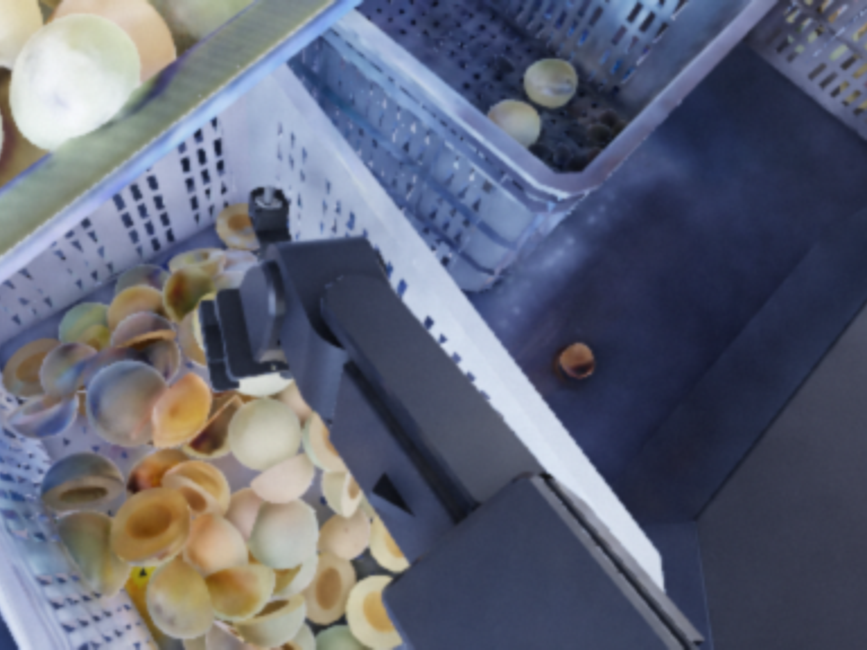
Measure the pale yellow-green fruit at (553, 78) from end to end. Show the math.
True size ≈ 5.8 cm
Edges: (533, 100), (568, 64)
Apparent size = sqrt((568 - 533)^2 + (100 - 64)^2) = 50 px
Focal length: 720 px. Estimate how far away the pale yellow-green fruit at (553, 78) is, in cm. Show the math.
Distance = focal length * true size / apparent size = 720 * 5.8 / 50 = 83.5 cm
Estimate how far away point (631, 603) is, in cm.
24.1
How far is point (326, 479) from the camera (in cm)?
63.4
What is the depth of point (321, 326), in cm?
37.7
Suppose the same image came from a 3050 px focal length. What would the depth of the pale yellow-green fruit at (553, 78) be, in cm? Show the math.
Distance = focal length * true size / apparent size = 3050 * 5.8 / 50 = 353.8 cm
